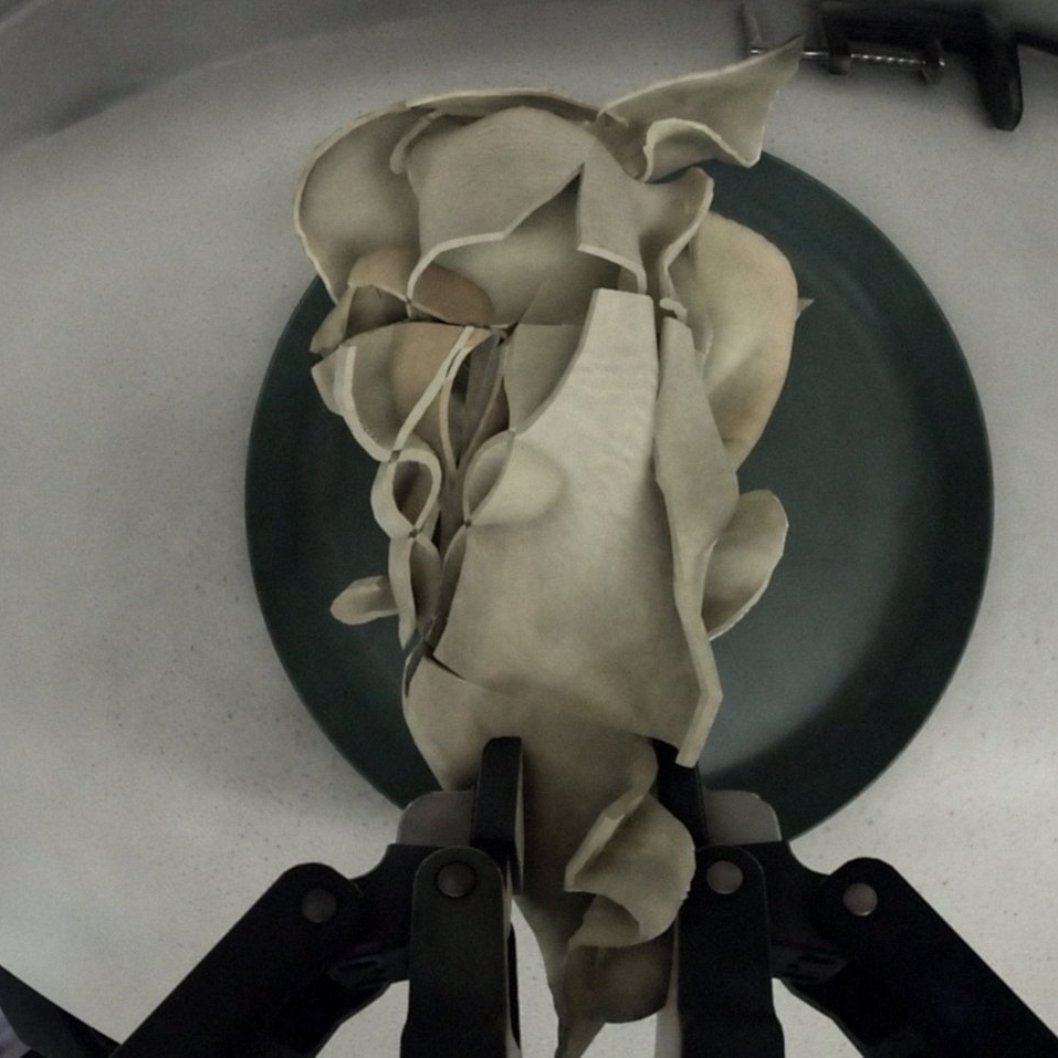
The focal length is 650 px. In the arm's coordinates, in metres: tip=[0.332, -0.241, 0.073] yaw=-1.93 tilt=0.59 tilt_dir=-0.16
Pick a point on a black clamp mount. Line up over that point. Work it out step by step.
Black clamp mount: pixel (872, 25)
Spot straight below the gripper: (619, 613)
Offset right in the image ~ 0.109 m
Offset up in the image ~ 0.236 m
Image right, in the arm's axes = (cos(yaw), sin(yaw)) = (cos(-1.93), sin(-1.93)) = (-0.352, -0.936)
Image up, in the arm's axes = (-sin(yaw), cos(yaw)) = (0.936, -0.352)
Move = offset right * image right + offset up * image up = 0.109 * (-0.352, -0.936) + 0.236 * (0.936, -0.352) = (0.183, -0.185) m
Goal = tip + move = (0.332, -0.241) + (0.183, -0.185) = (0.515, -0.426) m
Distance to move = sqrt(0.183**2 + (-0.185)**2) = 0.260 m
Lined up before the move (within 0.02 m)? 0.260 >= 0.02, so no
